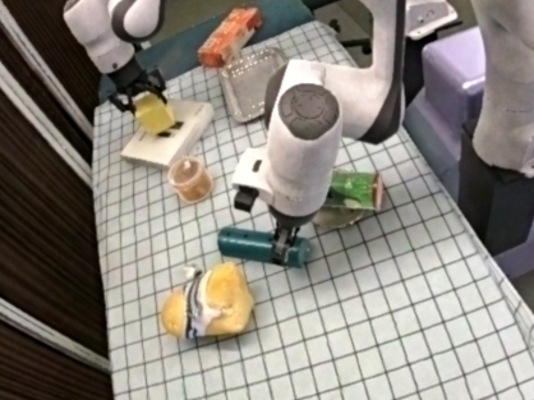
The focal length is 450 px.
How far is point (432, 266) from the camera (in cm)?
73.4
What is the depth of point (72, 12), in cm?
75.4
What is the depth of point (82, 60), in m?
1.60
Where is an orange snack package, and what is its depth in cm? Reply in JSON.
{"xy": [248, 24], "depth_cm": 124.0}
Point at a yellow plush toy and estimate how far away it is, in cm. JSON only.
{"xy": [205, 298], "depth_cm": 69.2}
